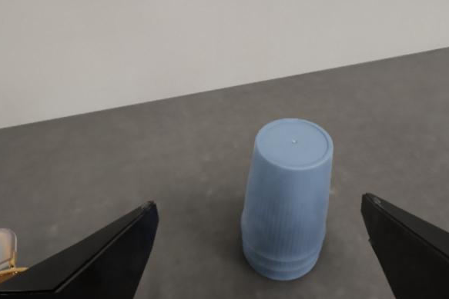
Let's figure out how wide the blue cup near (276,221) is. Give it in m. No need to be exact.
0.07 m
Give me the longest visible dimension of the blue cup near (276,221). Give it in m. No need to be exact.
0.13 m
